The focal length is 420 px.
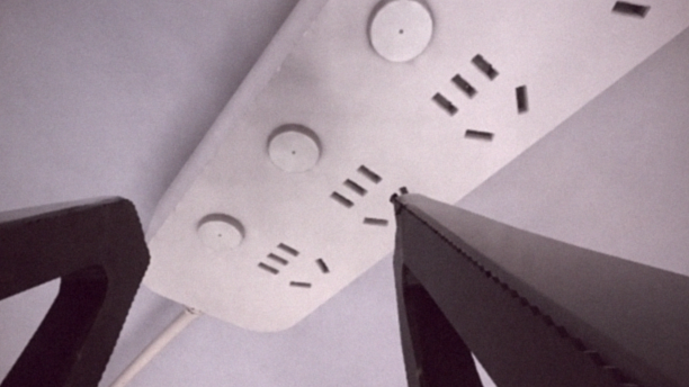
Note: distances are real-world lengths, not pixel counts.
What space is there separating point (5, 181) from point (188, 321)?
0.090m

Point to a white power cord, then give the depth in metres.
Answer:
(176, 325), 0.189 metres

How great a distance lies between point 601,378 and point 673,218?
206 mm

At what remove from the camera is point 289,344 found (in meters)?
0.240

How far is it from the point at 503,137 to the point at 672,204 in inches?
4.34

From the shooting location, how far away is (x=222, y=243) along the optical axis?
13.7 centimetres

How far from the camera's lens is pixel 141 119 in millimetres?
144

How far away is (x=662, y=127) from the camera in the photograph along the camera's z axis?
0.484 feet

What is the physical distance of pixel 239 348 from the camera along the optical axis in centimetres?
24.2

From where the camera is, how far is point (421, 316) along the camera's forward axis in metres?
0.060

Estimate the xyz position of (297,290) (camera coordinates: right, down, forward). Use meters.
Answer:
(-0.018, 0.037, 0.157)

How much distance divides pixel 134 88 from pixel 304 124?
65mm

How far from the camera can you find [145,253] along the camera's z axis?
7.5cm

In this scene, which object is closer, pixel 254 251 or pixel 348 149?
pixel 348 149

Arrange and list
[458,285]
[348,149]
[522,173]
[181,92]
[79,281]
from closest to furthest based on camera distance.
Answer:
[458,285] → [79,281] → [348,149] → [181,92] → [522,173]

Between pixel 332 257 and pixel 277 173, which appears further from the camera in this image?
pixel 332 257

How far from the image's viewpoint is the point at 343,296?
210 millimetres

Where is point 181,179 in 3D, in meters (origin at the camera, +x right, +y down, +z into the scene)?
(-0.056, -0.005, 0.144)
